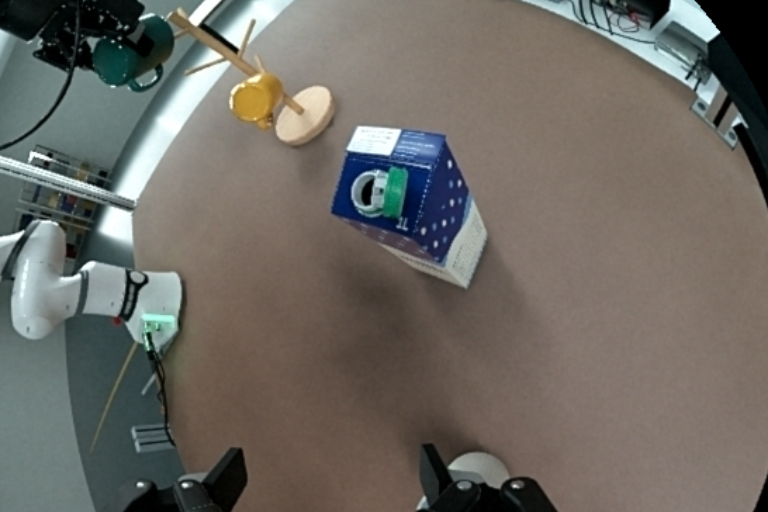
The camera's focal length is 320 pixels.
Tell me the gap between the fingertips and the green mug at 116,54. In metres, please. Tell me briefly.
Around 0.403 m, I'd say.

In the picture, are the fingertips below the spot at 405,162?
Yes.

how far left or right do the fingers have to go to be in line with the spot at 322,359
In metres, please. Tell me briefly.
Around 0.034 m left.

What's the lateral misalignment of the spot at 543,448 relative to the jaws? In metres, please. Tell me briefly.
Around 0.220 m right.

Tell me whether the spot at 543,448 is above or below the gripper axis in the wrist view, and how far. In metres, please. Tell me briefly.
Just 0.083 m down.

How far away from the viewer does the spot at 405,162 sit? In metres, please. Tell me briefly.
Looks like 0.194 m.

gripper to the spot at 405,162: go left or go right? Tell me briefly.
Right, that's it.

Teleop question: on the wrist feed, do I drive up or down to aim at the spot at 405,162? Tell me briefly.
Camera frame says up.

